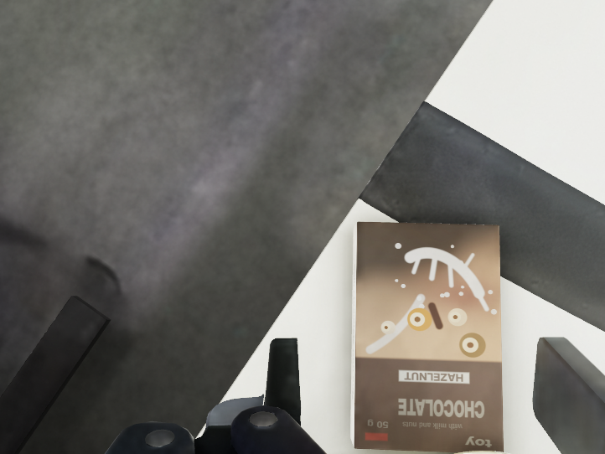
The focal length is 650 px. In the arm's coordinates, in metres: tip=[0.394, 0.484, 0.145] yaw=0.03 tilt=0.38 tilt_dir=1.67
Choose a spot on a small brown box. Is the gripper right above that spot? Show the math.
Small brown box: at (421, 297)
Spot straight below the gripper: (389, 352)
Gap right in the image ≈ 0.012 m
Gap up in the image ≈ 0.019 m
Image right, in the arm's axes = (cos(yaw), sin(yaw)) = (cos(0.03), sin(0.03)) = (1.000, 0.030)
Image up, in the arm's axes = (-sin(yaw), cos(yaw)) = (-0.030, 1.000)
Move = gap right × image right + gap up × image up = 0.012 × (1.000, 0.030) + 0.019 × (-0.030, 1.000) = (0.011, 0.019) m
Target = tip + move = (0.394, 0.484) + (0.011, 0.019) = (0.405, 0.503) m
Distance to move = √(0.011² + 0.019²) = 0.022 m
Lined up (within 0.02 m)? 0.022 ≥ 0.02, so no
